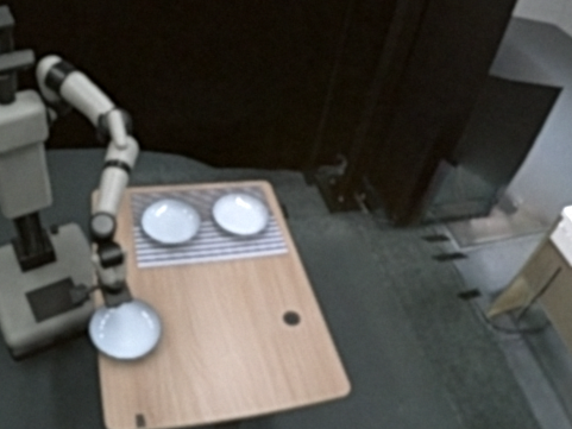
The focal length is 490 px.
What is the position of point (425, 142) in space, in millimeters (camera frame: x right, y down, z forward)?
(687, -347, 2319)

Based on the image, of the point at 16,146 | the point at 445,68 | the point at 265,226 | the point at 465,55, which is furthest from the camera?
the point at 445,68

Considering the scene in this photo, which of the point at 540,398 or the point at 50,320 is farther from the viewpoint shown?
the point at 540,398

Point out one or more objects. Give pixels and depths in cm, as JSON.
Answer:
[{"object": "white bowl", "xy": [250, 215], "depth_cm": 154.2}]

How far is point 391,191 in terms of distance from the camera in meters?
2.657

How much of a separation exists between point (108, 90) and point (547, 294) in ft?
7.562

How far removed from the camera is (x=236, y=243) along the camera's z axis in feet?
4.788

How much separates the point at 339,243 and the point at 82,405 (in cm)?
145.2

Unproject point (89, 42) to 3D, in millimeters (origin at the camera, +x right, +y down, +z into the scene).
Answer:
(-908, -777, 2020)

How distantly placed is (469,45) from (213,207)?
1305 millimetres

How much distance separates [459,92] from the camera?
2.054m

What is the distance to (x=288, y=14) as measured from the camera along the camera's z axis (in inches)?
83.93

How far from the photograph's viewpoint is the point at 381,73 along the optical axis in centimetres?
222.9

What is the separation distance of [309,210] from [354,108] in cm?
61.2

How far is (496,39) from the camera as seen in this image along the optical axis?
6.203 feet

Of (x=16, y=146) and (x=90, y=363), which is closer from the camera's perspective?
(x=16, y=146)

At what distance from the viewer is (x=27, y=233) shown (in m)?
1.630

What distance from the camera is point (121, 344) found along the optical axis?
1134 mm
